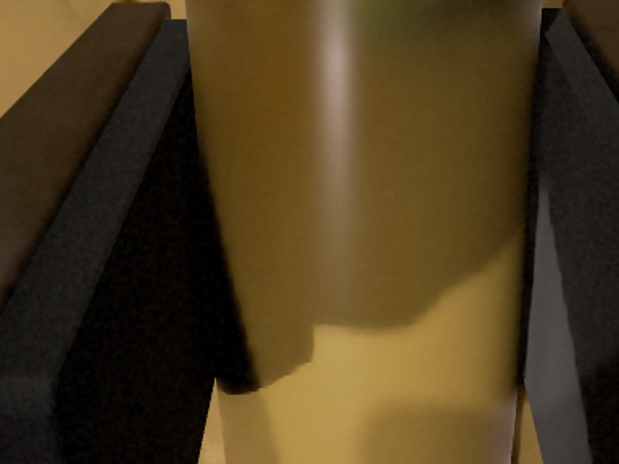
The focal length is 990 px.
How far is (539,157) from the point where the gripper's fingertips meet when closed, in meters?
0.015

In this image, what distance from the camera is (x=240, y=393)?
0.065 meters

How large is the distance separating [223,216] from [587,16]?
0.089 feet

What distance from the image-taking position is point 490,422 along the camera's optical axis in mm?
65

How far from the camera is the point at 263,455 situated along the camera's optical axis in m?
0.066

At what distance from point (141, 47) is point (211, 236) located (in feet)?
0.040

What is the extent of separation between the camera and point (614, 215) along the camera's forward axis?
0.044 m

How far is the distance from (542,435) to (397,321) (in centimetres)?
1.4

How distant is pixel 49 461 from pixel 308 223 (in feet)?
0.077

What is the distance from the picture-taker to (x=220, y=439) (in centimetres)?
13.6

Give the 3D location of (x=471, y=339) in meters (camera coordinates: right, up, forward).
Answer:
(0.010, -0.006, 0.059)

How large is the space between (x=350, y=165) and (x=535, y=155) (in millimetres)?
18

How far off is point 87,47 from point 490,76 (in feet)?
0.082

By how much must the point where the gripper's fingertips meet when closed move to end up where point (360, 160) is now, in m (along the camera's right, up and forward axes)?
(-0.002, -0.001, -0.022)

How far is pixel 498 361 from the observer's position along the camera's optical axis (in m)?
0.062

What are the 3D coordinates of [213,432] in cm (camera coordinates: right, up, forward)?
(-1.3, -2.7, 13.5)

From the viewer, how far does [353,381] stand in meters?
0.059

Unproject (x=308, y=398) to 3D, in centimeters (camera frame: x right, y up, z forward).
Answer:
(0.0, -1.0, 6.1)

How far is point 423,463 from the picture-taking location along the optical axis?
0.206 ft

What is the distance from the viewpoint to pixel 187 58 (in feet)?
0.199
